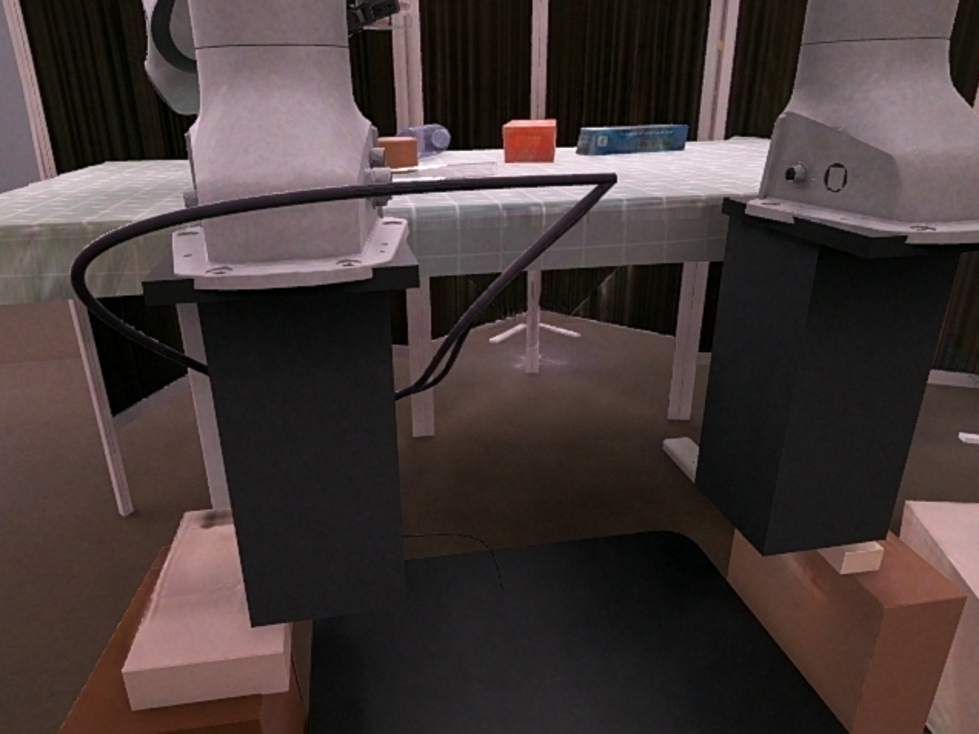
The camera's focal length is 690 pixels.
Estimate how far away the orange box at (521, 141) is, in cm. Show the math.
Actual size ≈ 8.5 cm
Opposite edges: (503, 141), (555, 141)
Apparent size = 555 − 503 = 52 px
Depth = focal length × actual size ÷ apparent size = 690 × 8.5 ÷ 52 = 112.8 cm
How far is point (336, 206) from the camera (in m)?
0.440
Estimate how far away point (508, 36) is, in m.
1.698
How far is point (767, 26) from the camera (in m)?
1.482
